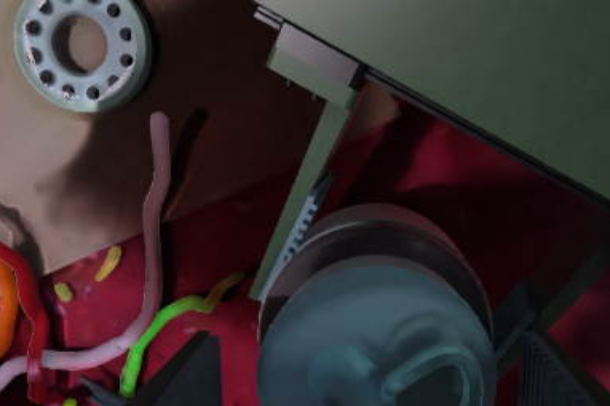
To line up with the white spool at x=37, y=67, the gripper must shift left.
The lateral move that lines the hand up with the pale pink strand at x=162, y=183 is 86 mm left.
Measured along the approach axis, the fingertips are short of the surface at x=293, y=211 by 23 mm.
In the pointing direction, the distance still to close between the jaws and the pale pink strand at x=162, y=183 is 76 mm.
With respect to the fingers, the bright green strand at x=174, y=310 is located on the left.
To bring the tool in line with the surface at x=293, y=211, nudge it left.
